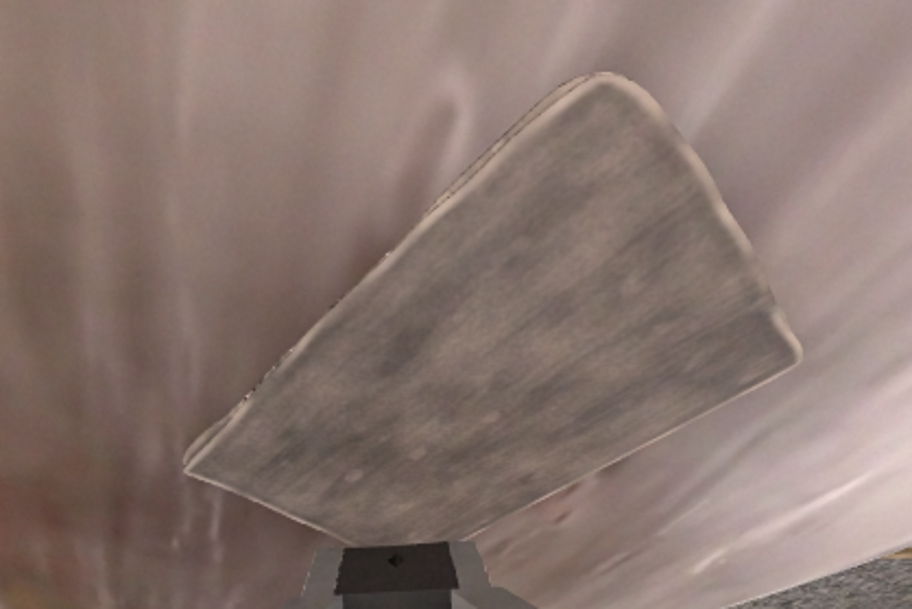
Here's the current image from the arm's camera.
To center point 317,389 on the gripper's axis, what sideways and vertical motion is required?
Left by 0.6 inches, up by 1.4 inches.

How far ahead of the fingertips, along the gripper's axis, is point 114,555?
1.7 inches.

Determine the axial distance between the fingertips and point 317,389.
0.2 inches.

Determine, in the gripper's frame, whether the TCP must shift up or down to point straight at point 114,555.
Down.

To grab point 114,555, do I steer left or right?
Left.

